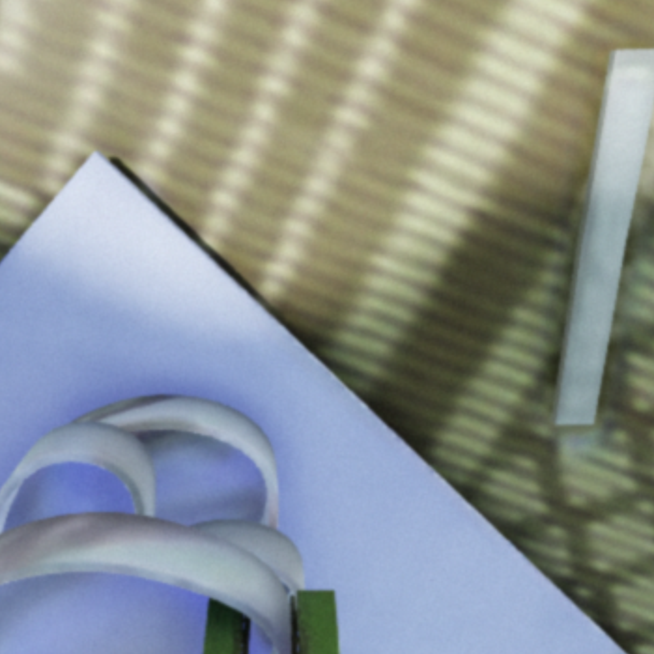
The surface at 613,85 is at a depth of 0.19 m.
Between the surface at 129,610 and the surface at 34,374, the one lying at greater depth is the surface at 34,374.
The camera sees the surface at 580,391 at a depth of 0.21 m.
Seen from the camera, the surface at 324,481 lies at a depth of 0.21 m.
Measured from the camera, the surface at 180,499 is 0.20 m away.
